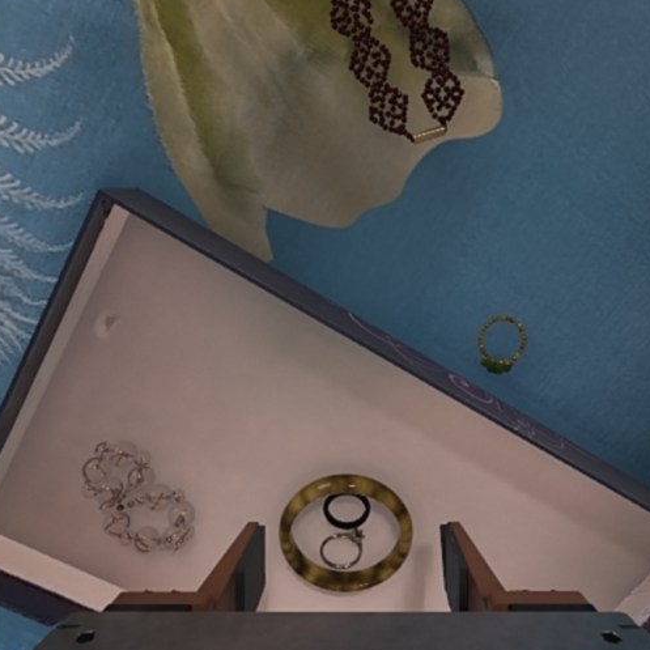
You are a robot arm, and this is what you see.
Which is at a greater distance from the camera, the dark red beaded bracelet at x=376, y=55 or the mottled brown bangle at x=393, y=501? the mottled brown bangle
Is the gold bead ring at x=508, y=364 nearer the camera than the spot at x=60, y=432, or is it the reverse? the gold bead ring at x=508, y=364
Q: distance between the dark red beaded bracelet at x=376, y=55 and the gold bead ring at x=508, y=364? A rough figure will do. 13 centimeters
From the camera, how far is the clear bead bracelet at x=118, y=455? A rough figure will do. 22 centimeters
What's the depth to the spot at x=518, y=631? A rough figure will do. 11 centimeters
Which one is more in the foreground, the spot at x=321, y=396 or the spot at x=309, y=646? the spot at x=309, y=646
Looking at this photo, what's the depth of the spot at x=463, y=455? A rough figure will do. 22 centimeters
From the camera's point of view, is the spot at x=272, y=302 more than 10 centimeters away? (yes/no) yes
